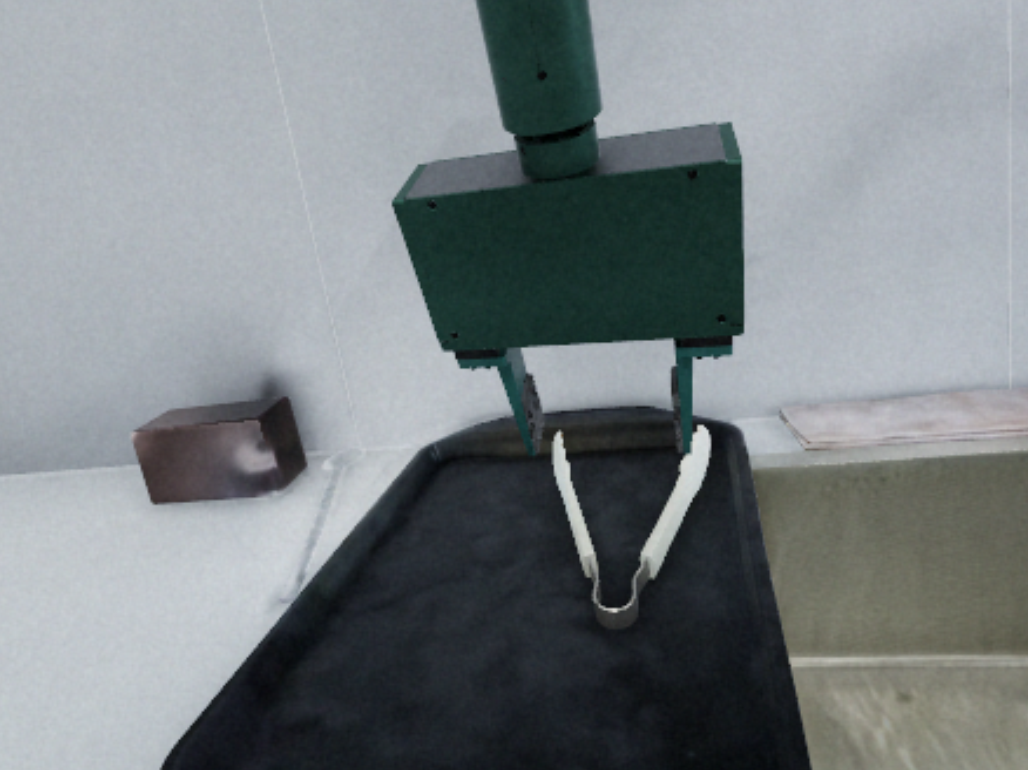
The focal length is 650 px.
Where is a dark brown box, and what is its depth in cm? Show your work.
Position in the image: (207, 463)
Endpoints: (214, 403), (224, 499)
Size in pixels = sqrt((224 - 214)^2 + (499 - 403)^2) = 97 px
Real size: about 9.2 cm
Depth = focal length * real size / size in pixels = 650 * 9.2 / 97 = 61.6 cm
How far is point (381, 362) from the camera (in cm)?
64.9
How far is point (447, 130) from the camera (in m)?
0.58
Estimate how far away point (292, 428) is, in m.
0.63
